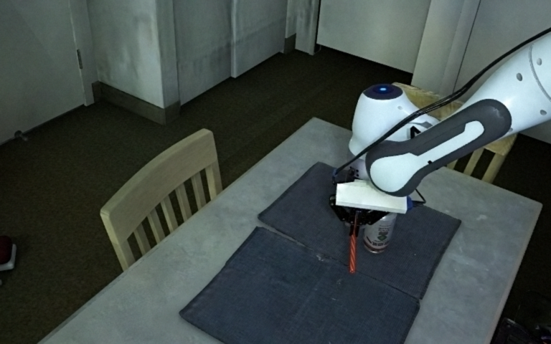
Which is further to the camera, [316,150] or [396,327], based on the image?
[316,150]

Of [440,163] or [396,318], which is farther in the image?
[396,318]

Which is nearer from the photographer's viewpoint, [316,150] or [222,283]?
[222,283]

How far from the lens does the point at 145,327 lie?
43.83 inches

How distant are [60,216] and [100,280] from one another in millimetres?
458

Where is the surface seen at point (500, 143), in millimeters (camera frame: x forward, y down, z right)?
(1639, -86, 683)

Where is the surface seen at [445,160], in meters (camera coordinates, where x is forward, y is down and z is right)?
(0.825, -0.017, 0.259)

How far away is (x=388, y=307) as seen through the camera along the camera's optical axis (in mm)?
1196

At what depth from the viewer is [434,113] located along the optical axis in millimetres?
1729

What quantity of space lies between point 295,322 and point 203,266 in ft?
0.841

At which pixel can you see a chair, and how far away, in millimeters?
[200, 145], 1476 millimeters

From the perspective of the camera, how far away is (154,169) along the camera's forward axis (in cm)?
134.4

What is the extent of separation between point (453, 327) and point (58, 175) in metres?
2.150

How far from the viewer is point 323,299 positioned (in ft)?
3.943

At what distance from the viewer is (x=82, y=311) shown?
1.135 m

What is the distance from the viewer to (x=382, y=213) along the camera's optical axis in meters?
1.118

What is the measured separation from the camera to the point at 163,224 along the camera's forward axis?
2.447 meters

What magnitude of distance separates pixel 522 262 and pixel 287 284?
1.603 m
